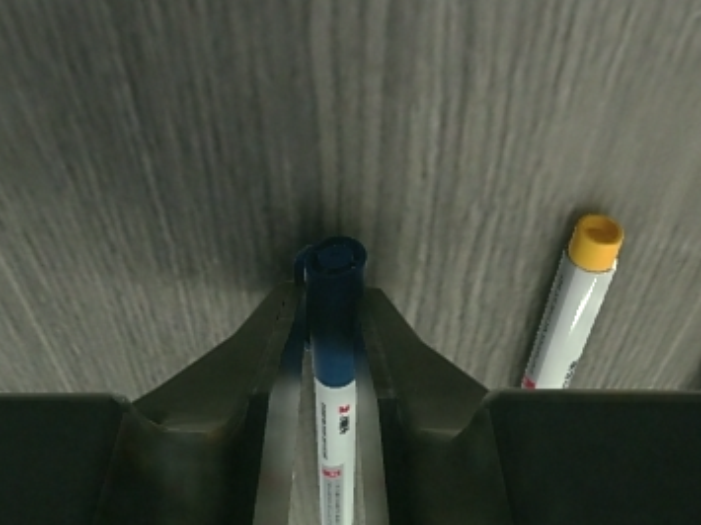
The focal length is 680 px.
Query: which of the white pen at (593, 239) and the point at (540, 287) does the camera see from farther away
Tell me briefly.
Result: The point at (540, 287) is further away.
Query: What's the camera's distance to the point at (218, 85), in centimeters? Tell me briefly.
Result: Somewhere near 11.5 centimetres.
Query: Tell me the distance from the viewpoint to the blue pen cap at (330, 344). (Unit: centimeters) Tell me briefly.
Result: Approximately 14.6 centimetres.
